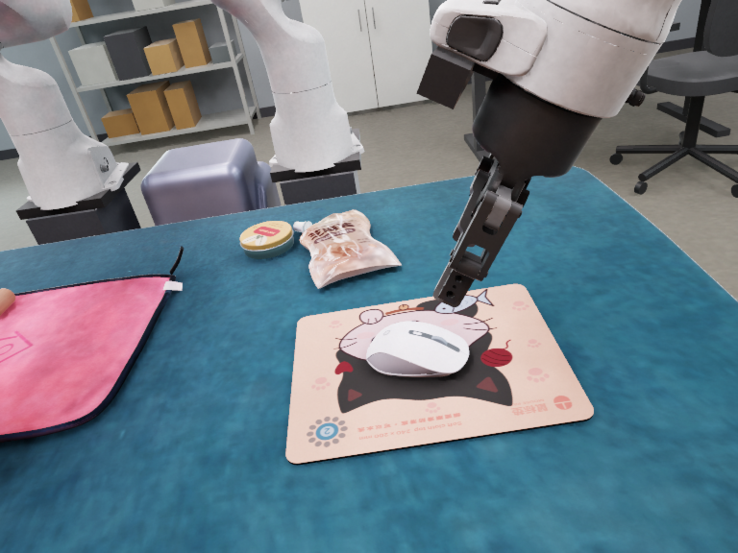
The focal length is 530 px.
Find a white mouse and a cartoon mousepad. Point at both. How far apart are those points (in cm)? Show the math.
White mouse: pixel (393, 349), depth ≈ 48.7 cm
Cartoon mousepad: pixel (503, 375), depth ≈ 47.6 cm
Gap in the image plane ≈ 10.1 cm
Depth gap = 48.7 - 47.6 = 1.1 cm
Straight-line distance = √(gap in the image plane² + depth gap²) = √(10.1² + 1.1²) = 10.2 cm
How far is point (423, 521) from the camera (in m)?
0.372
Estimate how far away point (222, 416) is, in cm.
48.9
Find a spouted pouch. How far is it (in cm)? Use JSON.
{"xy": [355, 252], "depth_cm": 66.5}
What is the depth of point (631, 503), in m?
0.361
